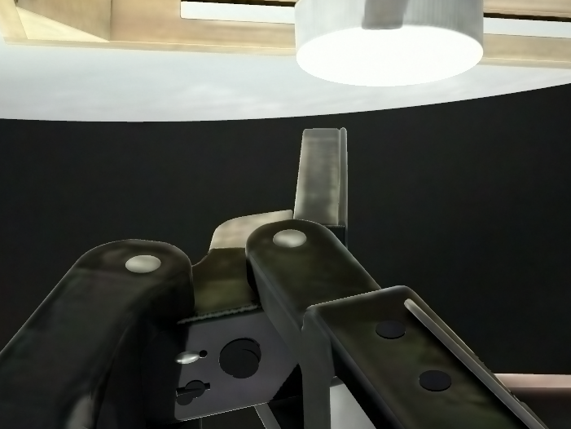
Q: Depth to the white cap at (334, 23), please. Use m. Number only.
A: 0.19
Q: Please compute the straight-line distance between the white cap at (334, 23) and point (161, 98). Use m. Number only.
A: 0.43
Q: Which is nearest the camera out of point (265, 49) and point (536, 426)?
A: point (536, 426)
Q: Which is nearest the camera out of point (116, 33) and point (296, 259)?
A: point (296, 259)
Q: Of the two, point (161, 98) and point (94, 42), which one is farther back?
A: point (161, 98)
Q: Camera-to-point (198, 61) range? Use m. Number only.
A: 0.54
